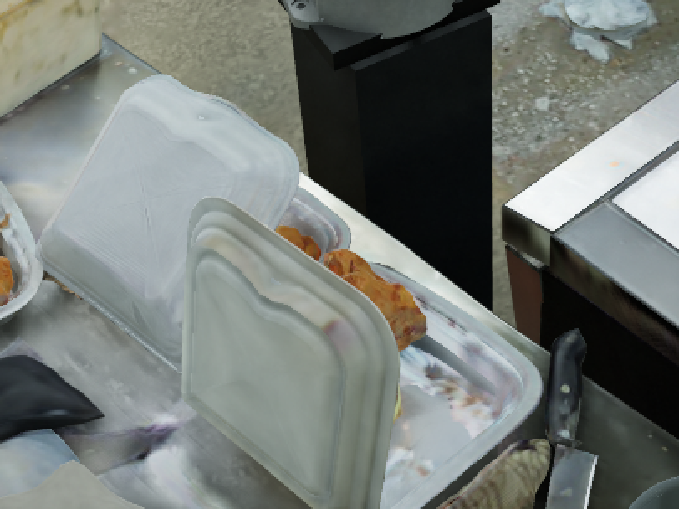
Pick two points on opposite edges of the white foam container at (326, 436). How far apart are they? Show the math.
Actual span ≈ 23.3 cm
Edge pixels: (185, 274), (471, 465)
Span in pixels = √((471 − 185)² + (465 − 274)²) = 344 px
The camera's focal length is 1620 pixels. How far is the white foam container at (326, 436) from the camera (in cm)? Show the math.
Distance from the camera = focal length × actual span / span in pixels = 1620 × 23.3 / 344 = 109.7 cm
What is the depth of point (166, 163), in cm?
119.0
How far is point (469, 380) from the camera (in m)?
1.183
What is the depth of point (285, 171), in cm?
116.2
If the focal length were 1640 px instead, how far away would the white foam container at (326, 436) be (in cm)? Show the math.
Distance from the camera = focal length × actual span / span in pixels = 1640 × 23.3 / 344 = 111.1 cm
